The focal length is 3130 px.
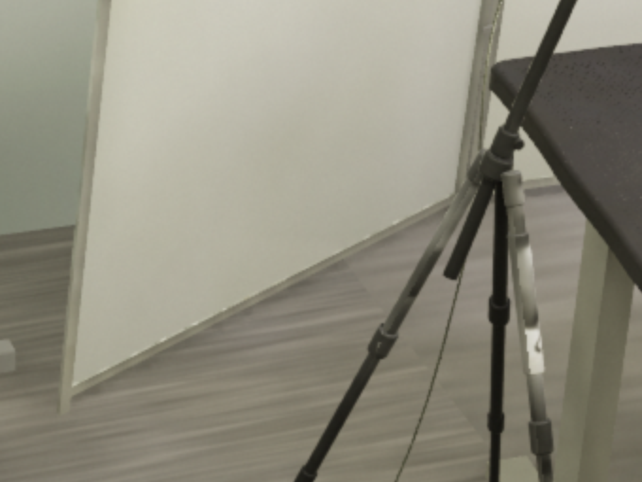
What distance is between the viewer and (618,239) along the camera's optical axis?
13.908ft

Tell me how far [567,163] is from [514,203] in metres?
0.261

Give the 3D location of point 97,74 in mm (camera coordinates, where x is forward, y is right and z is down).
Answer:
(4707, -336, -250)

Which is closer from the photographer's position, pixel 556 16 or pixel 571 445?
pixel 556 16

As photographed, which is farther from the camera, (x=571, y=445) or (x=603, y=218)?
(x=571, y=445)

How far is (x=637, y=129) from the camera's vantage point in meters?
4.492

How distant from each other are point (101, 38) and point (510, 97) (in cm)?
62.1

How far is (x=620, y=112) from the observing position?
14.872 ft

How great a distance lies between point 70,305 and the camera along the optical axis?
195.17 inches

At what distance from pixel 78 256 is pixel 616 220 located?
1011mm

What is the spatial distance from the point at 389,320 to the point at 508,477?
692 millimetres

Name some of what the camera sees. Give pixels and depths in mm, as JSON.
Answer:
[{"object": "light stand", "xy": [510, 216], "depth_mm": 4161}]

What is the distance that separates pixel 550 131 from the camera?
4.466 metres

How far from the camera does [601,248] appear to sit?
4.497 meters

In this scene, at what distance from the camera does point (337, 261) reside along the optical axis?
5.502 m

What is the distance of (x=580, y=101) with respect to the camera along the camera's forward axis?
14.944 ft

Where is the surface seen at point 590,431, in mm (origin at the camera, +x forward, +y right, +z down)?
(4641, 400, 283)
